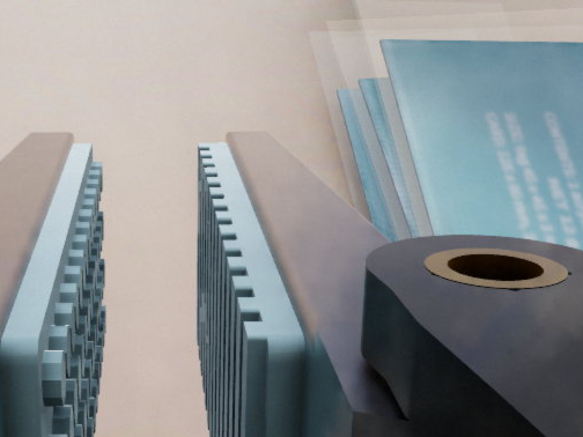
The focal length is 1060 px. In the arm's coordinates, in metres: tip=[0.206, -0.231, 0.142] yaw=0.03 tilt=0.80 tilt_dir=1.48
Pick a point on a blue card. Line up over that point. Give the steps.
Blue card: at (370, 111)
Going straight down, the gripper lands at: (111, 422)
Gap right in the picture ≈ 0.044 m
Gap up in the picture ≈ 0.053 m
Picture right, in the arm's axes = (cos(yaw), sin(yaw)) = (cos(0.03), sin(0.03)) = (1.000, 0.030)
Picture up, in the arm's axes = (-sin(yaw), cos(yaw)) = (-0.030, 1.000)
Move = gap right * picture right + gap up * picture up = 0.044 * (1.000, 0.030) + 0.053 * (-0.030, 1.000) = (0.042, 0.054) m
Goal = tip + move = (0.206, -0.231) + (0.042, 0.054) = (0.248, -0.177) m
Length of the move = sqrt(0.042^2 + 0.054^2) = 0.068 m
Lined up before moving (within 0.02 m)? 0.068 >= 0.02, so no
